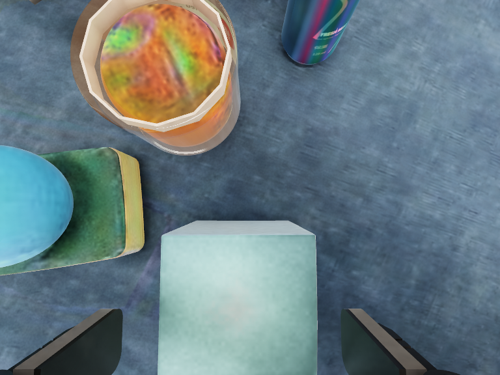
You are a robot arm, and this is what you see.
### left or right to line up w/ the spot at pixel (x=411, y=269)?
right

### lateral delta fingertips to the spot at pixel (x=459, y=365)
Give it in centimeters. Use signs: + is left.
-15.8

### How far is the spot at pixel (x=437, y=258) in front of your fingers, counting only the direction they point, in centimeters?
7.8

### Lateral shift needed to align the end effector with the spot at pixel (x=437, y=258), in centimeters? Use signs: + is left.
-14.6

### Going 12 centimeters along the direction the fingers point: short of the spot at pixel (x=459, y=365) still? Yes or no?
no

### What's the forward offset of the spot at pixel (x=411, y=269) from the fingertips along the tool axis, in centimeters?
7.8

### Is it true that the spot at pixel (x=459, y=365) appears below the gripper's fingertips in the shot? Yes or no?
yes

